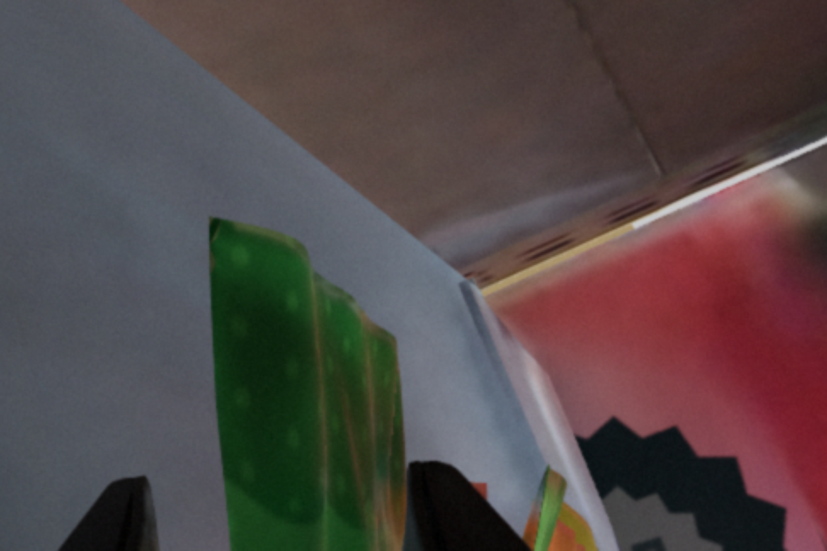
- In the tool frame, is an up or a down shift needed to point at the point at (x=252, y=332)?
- Down
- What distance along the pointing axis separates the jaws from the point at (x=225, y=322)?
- 4.5 cm
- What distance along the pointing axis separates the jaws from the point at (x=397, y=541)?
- 9.5 cm
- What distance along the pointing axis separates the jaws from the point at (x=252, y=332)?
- 4.6 cm
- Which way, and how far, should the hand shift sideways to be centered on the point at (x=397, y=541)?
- Right 2.8 cm
